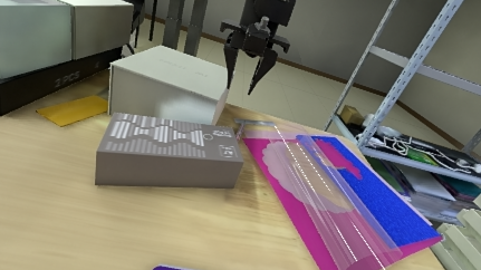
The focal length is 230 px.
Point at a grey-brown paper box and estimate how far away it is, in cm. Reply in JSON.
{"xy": [201, 158], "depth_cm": 32.4}
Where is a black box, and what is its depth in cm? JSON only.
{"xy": [38, 86], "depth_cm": 39.5}
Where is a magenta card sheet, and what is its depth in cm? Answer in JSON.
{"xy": [286, 198], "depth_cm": 38.7}
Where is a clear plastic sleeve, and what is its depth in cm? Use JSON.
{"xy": [311, 170], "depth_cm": 39.1}
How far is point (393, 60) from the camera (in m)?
1.17
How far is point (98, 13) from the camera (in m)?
0.47
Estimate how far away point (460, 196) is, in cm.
149.7
